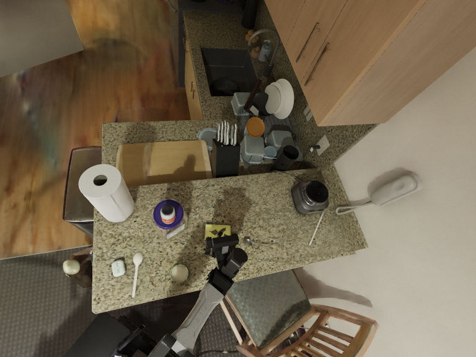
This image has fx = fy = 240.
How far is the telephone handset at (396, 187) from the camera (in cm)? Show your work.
Actual size: about 20.1 cm
Endpoints: (370, 199), (415, 179)
Size in the image = sqrt((415 - 370)^2 + (199 - 179)^2) = 49 px
Depth = focal length * actual size / size in the image = 240 * 20.1 / 49 = 98.4 cm
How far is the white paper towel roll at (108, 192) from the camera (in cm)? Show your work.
Actual size: about 15.1 cm
Endpoints: (93, 206), (123, 179)
Size in the image = sqrt((123 - 93)^2 + (206 - 179)^2) = 40 px
Depth = focal length * actual size / size in the image = 240 * 15.1 / 40 = 90.6 cm
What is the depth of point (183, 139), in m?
1.44
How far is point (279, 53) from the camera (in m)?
1.73
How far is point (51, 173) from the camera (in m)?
2.01
